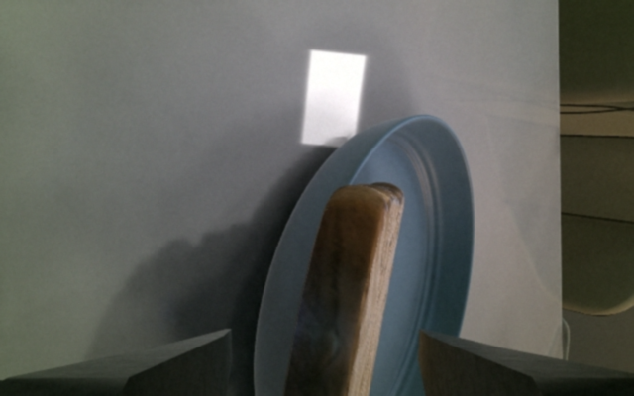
Looking through the camera, the brown bread slice @ 354,214 is about 21.6 centimeters away.
From the lens, the spot at 129,319 is about 23.0 centimeters away.
Between the spot at 441,177 and the spot at 576,257, the greater distance from the camera belongs to the spot at 576,257.
Between the spot at 520,214 and the spot at 247,255, the greater distance from the camera belongs to the spot at 520,214.
The spot at 282,159 sits 29.3 centimeters from the camera.
The camera is separated from the spot at 72,119 by 19.7 centimeters.
Measured in 3D, the distance from the brown bread slice @ 354,214 to the spot at 441,177 is 20.2 centimeters.
